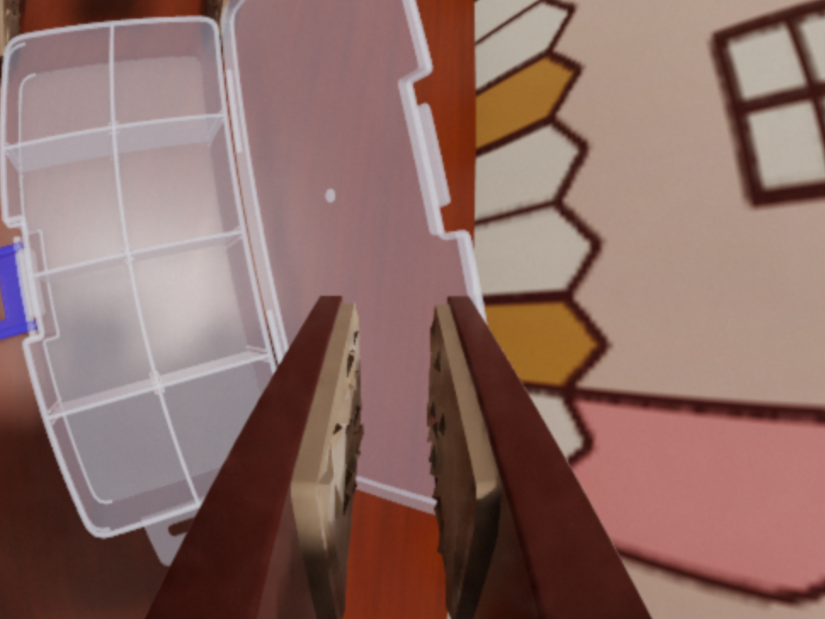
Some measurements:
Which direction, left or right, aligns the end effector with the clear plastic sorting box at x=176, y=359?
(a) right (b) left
(b)
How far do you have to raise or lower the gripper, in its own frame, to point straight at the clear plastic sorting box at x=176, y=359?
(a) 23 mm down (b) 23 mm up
(a)
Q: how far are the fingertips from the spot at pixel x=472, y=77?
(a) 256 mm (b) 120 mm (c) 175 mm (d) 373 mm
(c)
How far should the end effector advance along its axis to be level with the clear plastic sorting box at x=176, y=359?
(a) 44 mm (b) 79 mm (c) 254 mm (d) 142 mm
(a)
